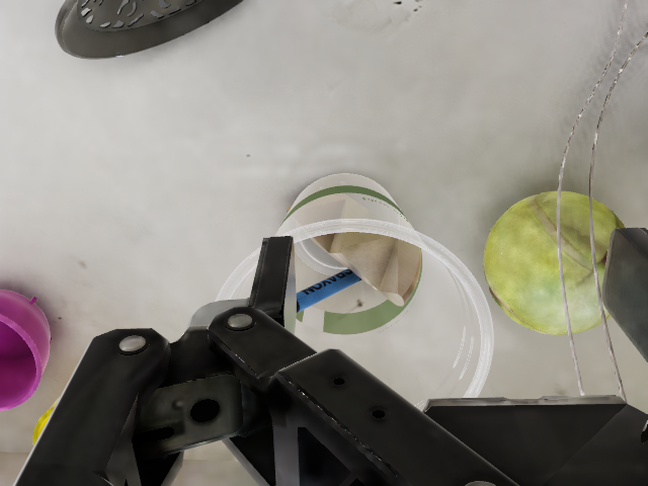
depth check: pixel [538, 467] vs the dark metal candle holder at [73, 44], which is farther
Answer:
the dark metal candle holder at [73, 44]
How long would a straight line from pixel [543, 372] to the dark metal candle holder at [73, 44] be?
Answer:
10.9 inches
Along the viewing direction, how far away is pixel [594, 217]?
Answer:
10.3 inches
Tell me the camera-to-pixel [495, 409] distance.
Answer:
3.9 inches
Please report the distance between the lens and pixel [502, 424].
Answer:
3.7 inches
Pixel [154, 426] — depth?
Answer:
4.4 inches
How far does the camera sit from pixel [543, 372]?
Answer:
13.7 inches
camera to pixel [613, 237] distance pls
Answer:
6.2 inches
